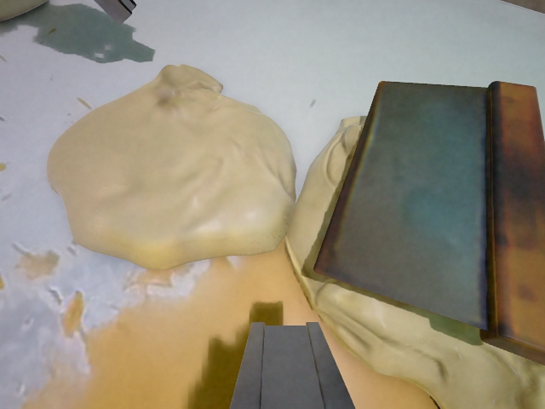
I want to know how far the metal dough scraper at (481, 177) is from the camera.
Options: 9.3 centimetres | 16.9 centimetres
16.9 centimetres
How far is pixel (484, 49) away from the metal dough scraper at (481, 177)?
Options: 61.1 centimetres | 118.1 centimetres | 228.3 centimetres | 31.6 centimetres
31.6 centimetres
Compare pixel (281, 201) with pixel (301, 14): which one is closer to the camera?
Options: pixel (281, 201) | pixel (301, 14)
pixel (281, 201)
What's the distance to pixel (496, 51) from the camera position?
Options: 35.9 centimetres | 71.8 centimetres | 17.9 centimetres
35.9 centimetres
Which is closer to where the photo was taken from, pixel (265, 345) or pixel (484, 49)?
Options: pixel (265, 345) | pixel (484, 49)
pixel (265, 345)
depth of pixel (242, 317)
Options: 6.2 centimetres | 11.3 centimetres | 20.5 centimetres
20.5 centimetres
